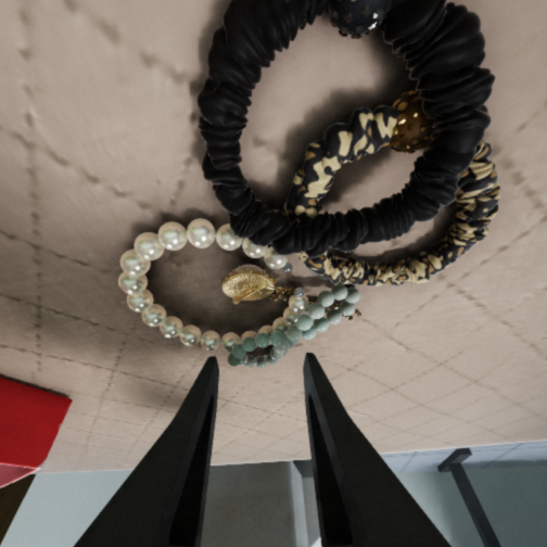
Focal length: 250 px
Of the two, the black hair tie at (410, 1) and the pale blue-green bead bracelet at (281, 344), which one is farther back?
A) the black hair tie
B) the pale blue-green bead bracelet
B
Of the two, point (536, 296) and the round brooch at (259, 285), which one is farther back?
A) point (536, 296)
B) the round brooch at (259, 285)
A
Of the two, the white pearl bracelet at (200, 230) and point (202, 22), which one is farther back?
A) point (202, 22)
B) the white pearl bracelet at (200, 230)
B
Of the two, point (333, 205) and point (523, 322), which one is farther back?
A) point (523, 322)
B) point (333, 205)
A
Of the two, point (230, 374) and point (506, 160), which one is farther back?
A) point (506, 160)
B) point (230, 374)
B
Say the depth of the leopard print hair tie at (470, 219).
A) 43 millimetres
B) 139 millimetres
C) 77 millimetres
C
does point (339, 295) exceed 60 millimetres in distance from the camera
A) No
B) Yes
B
